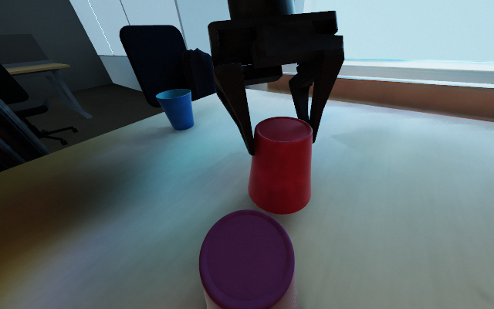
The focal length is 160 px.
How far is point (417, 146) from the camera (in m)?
0.29
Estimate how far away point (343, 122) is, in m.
0.38
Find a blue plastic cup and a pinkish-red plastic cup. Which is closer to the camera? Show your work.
Blue plastic cup: pixel (177, 113), depth ≈ 36.7 cm
Pinkish-red plastic cup: pixel (276, 143), depth ≈ 13.2 cm
Depths: 13.2 < 36.7
Answer: pinkish-red plastic cup
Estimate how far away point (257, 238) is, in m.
0.10
